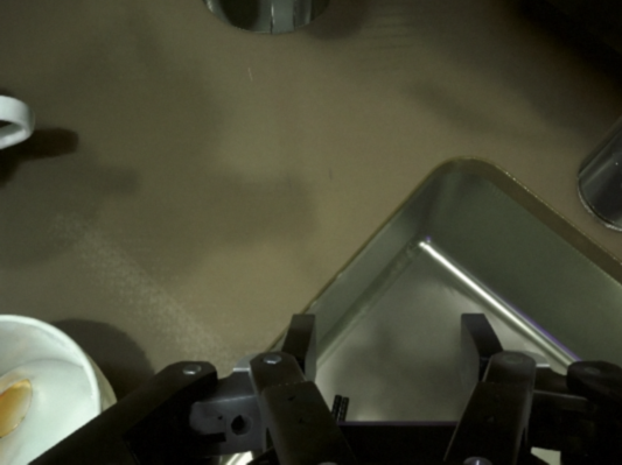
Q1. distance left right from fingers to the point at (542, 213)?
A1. Right 10.5 cm

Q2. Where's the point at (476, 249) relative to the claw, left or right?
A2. Right

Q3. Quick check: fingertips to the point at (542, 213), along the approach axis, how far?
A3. 21.4 cm

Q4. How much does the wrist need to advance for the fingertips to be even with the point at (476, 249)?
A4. 33.2 cm

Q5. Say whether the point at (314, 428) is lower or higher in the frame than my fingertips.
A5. Lower

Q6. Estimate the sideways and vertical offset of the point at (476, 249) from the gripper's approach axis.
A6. Right 8.3 cm, then down 5.1 cm

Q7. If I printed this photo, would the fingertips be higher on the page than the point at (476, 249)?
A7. No

